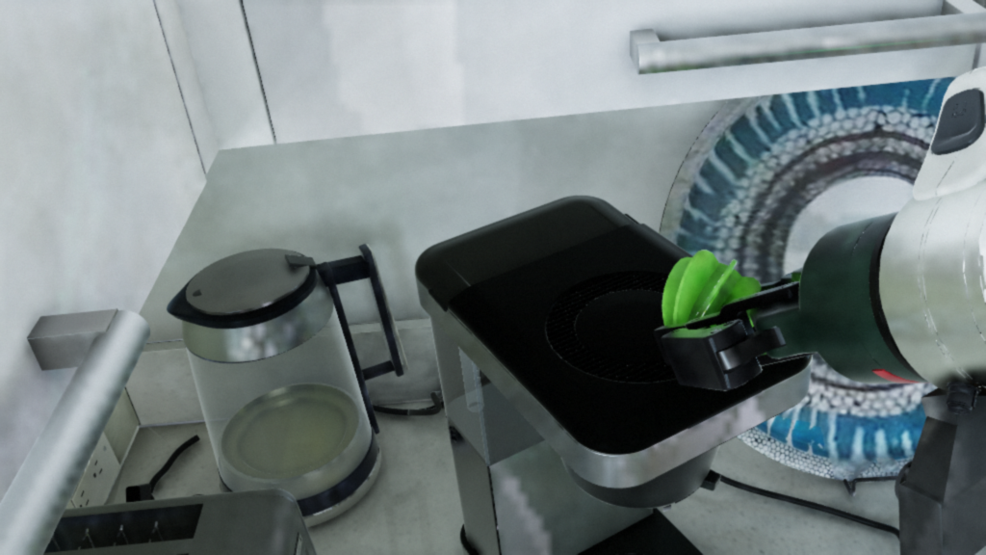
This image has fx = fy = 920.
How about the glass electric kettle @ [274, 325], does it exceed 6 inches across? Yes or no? yes
